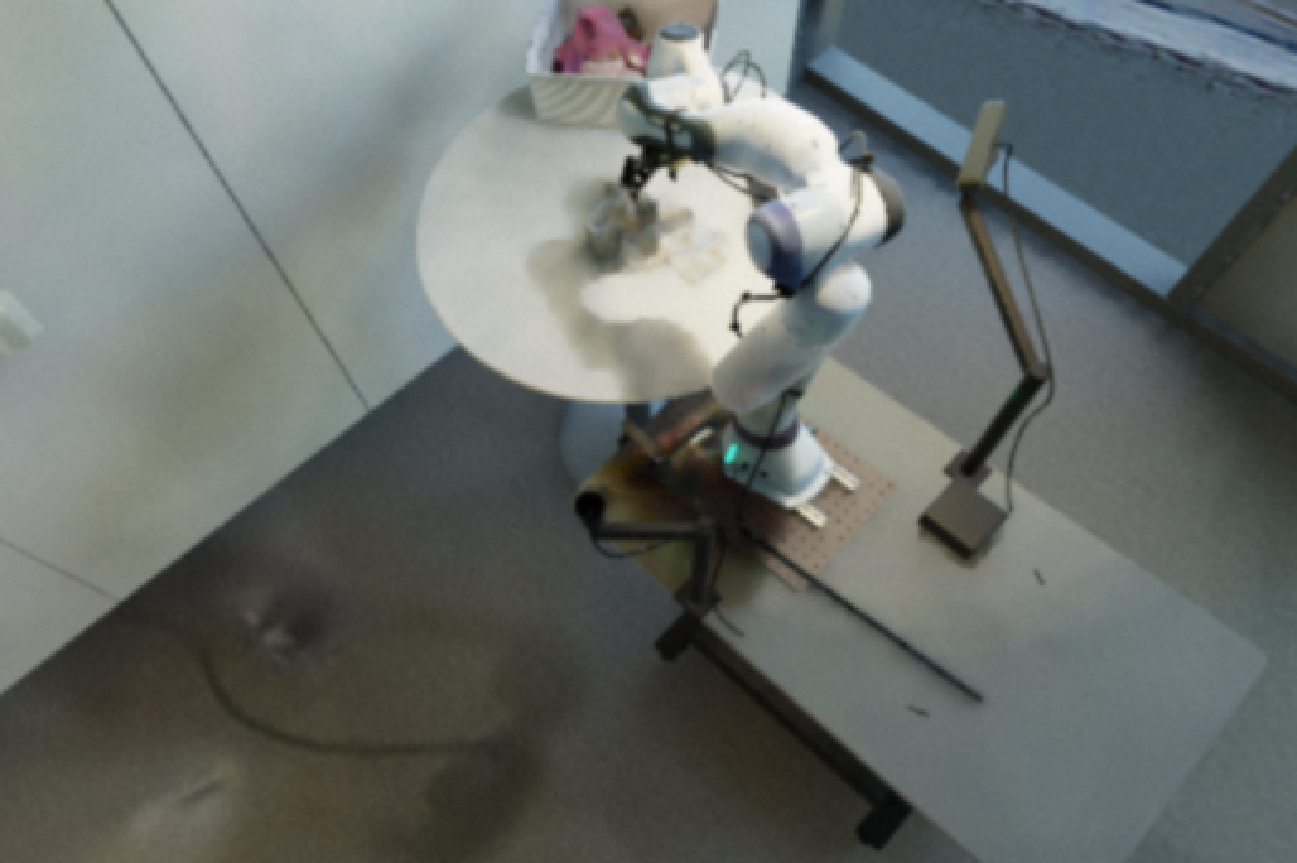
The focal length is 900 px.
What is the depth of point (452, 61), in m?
2.24
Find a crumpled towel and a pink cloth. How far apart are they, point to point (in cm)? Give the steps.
Crumpled towel: pixel (654, 220), depth: about 184.9 cm
Pink cloth: pixel (606, 36), depth: about 194.4 cm
Difference in the image plane: about 43.1 cm
Depth difference = 194.4 - 184.9 = 9.5 cm
Straight-line distance = sqrt(difference in the image plane^2 + depth difference^2) = sqrt(43.1^2 + 9.5^2) = 44.1 cm
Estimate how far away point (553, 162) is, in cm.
200.4
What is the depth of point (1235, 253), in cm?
255.2
